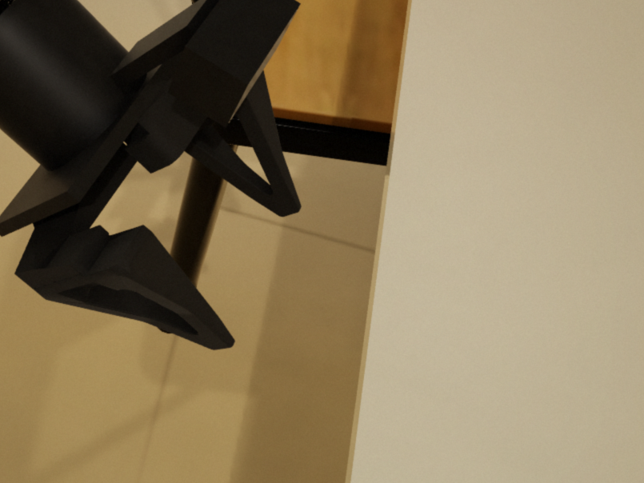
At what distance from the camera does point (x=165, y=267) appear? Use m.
approx. 0.301m
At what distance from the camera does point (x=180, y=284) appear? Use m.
approx. 0.310m
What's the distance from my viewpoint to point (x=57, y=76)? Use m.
approx. 0.290m
